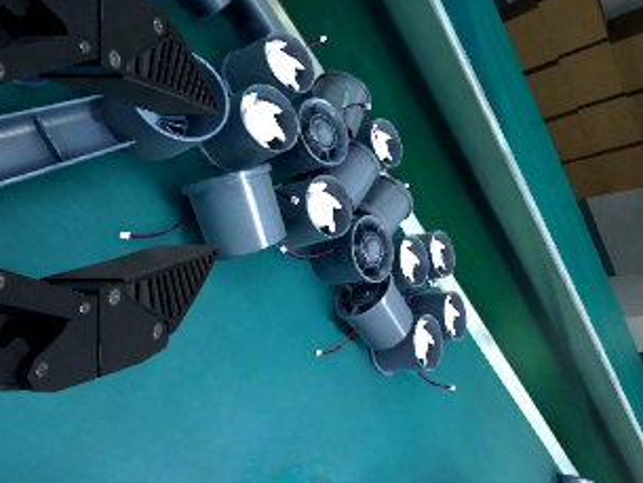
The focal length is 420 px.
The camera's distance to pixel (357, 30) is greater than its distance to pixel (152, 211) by 9 inches.
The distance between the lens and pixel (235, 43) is 15 inches.
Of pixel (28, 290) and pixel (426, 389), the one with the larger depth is pixel (426, 389).
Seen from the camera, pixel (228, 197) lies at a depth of 12 inches.
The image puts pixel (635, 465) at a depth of 49 inches.
